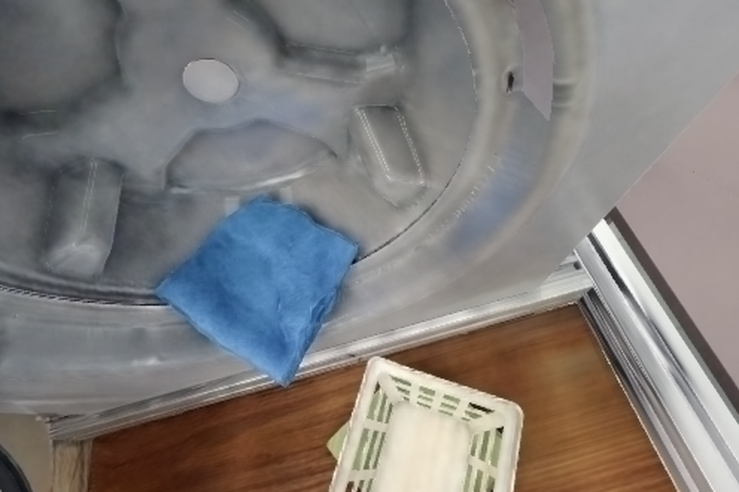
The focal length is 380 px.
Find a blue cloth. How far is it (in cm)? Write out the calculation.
Position in the image: (271, 263)
Opposite edges: (217, 344), (301, 210)
Apparent size = sqrt((301 - 217)^2 + (344 - 210)^2) = 158 px
Actual size: about 10.2 cm
Depth = focal length * actual size / apparent size = 380 * 10.2 / 158 = 24.5 cm
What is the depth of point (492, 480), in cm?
27.1
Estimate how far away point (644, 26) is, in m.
0.090
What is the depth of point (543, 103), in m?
0.124
